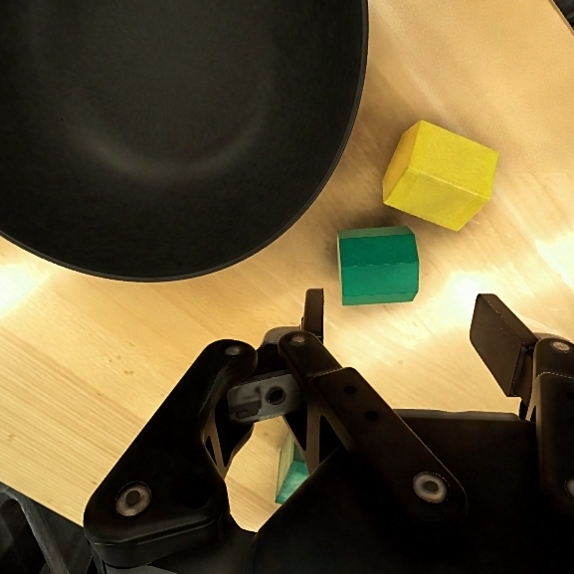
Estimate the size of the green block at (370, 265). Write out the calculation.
Real size ≈ 3.8 cm
Edges: (338, 268), (418, 263)
Apparent size = √((418 − 338)² + (268 − 263)²) = 80 px
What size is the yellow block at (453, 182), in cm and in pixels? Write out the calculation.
Real size ≈ 5.0 cm
Edges: (392, 157), (490, 198)
Apparent size = √((490 − 392)² + (198 − 157)²) = 106 px
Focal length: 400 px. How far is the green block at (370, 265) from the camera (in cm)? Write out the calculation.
Distance from the camera = focal length × real size / apparent size = 400 × 3.8 / 80 = 19.0 cm
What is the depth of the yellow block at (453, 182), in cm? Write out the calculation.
Distance from the camera = focal length × real size / apparent size = 400 × 5.0 / 106 = 18.9 cm
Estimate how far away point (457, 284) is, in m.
0.231
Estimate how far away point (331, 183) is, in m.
0.210
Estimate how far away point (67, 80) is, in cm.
18.6
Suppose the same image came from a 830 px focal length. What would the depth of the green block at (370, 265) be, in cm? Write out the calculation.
Distance from the camera = focal length × real size / apparent size = 830 × 3.8 / 80 = 39.4 cm
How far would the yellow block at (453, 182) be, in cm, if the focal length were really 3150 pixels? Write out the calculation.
Distance from the camera = focal length × real size / apparent size = 3150 × 5.0 / 106 = 148.6 cm
